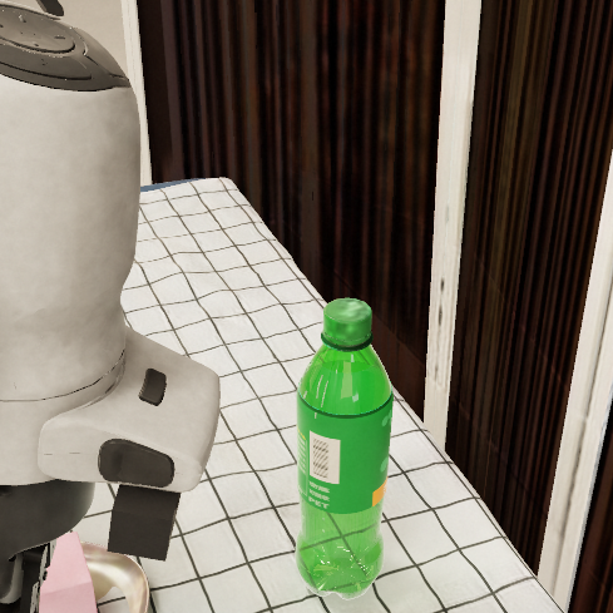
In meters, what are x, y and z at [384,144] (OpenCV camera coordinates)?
(0.108, -0.224, 1.458)

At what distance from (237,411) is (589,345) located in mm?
365

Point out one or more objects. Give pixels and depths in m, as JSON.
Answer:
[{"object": "green plastic bottle", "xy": [334, 522], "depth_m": 0.689}]

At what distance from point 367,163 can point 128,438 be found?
1.096 m

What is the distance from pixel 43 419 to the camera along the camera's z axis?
412mm

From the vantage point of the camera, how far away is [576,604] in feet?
3.893

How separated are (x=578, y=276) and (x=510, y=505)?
1.339 feet

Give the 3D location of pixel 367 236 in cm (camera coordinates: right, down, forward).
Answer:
(9.0, -10.3, 153.8)

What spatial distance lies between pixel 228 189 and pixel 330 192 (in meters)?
0.236

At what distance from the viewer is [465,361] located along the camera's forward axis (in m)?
1.570

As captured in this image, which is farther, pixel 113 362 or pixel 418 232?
pixel 418 232

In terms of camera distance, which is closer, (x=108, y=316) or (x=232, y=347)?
(x=108, y=316)

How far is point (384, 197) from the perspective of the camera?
150.1cm

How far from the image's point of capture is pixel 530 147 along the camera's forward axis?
119.5 cm

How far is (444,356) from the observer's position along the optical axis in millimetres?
1588

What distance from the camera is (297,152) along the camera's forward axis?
4.885 feet

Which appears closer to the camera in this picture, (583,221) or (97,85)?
(97,85)

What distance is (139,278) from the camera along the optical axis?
1123 mm
